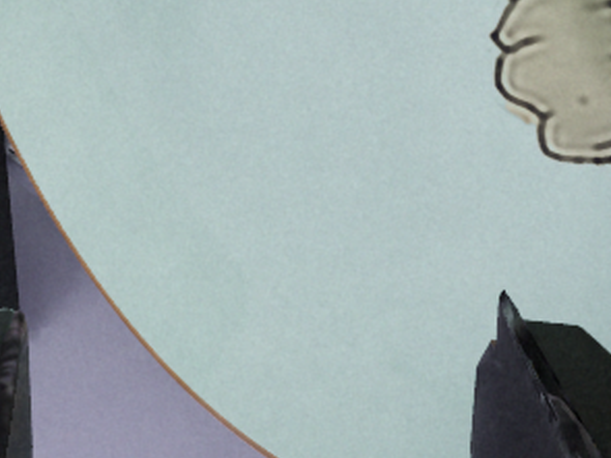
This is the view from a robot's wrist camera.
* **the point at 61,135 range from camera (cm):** 27.5
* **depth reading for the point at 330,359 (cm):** 24.5
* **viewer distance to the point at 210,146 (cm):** 25.6
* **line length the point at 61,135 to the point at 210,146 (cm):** 3.6
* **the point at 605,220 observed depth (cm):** 19.3
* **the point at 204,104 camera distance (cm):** 25.3
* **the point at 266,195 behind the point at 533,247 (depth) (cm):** 4.3
